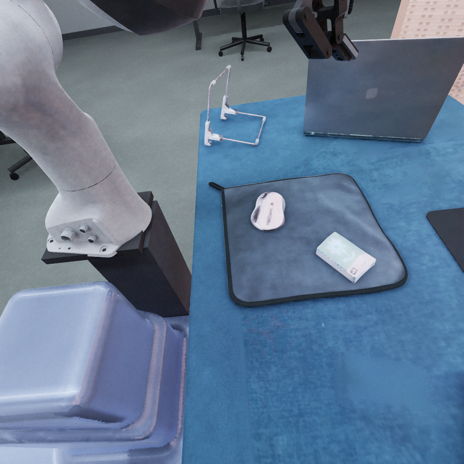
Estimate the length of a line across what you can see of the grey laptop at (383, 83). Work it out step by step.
Actual size ≈ 22.0 cm
Edges: (380, 139), (387, 39)
Size in pixels = √((387 − 380)² + (139 − 39)²) = 100 px
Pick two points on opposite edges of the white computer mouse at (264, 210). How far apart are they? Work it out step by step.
Actual size ≈ 6.0 cm
Edges: (253, 210), (283, 211)
Size in pixels = √((283 − 253)² + (211 − 210)²) = 30 px
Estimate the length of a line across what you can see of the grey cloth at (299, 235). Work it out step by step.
Actual size ≈ 29.6 cm
Edges: (224, 245), (381, 226)
Size in pixels = √((381 − 224)² + (245 − 226)²) = 158 px
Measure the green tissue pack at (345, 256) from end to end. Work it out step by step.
Actual size ≈ 8.3 cm
Edges: (324, 240), (365, 271)
Size in pixels = √((365 − 324)² + (271 − 240)²) = 51 px
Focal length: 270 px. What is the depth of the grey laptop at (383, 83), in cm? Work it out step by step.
Distance from the camera = focal length × actual size ÷ size in pixels = 270 × 22.0 ÷ 100 = 59.4 cm
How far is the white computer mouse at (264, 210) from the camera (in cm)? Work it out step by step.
Distance from the camera = focal length × actual size ÷ size in pixels = 270 × 6.0 ÷ 30 = 54.0 cm
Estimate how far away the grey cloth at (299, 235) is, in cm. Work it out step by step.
Distance from the camera = focal length × actual size ÷ size in pixels = 270 × 29.6 ÷ 158 = 50.6 cm
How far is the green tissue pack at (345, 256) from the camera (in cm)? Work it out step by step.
Distance from the camera = focal length × actual size ÷ size in pixels = 270 × 8.3 ÷ 51 = 43.9 cm
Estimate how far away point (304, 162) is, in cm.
65.9
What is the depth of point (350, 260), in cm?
44.3
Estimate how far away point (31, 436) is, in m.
0.427
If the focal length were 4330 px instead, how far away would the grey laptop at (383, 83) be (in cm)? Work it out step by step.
Distance from the camera = focal length × actual size ÷ size in pixels = 4330 × 22.0 ÷ 100 = 952.6 cm
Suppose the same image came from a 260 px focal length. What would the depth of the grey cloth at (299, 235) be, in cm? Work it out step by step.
Distance from the camera = focal length × actual size ÷ size in pixels = 260 × 29.6 ÷ 158 = 48.7 cm
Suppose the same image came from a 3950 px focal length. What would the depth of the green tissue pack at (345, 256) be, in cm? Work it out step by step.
Distance from the camera = focal length × actual size ÷ size in pixels = 3950 × 8.3 ÷ 51 = 642.8 cm
